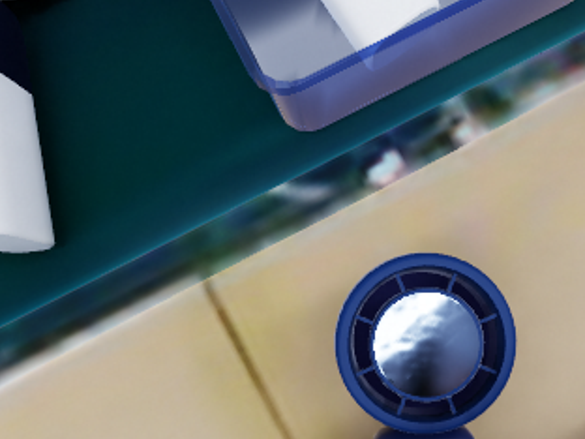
What distance is pixel (216, 30) from the camera at? -> ~25.3 cm.
closer to camera: pixel (359, 111) or the dark blue handheld fan at (443, 344)? -> The dark blue handheld fan at (443, 344).
Give the depth of pixel (370, 4) relative to the camera. -> ~20.5 cm.
How far is pixel (149, 40) from me, looking through this camera? -> ~25.8 cm.
Depth check: which is nearer the camera, pixel (344, 323) or pixel (180, 302)? -> Pixel (344, 323).
How far is pixel (525, 188) from where the picture was taken? -> ~19.1 cm.
How distant is the dark blue handheld fan at (443, 344) from pixel (344, 323)? -> ~2.9 cm.
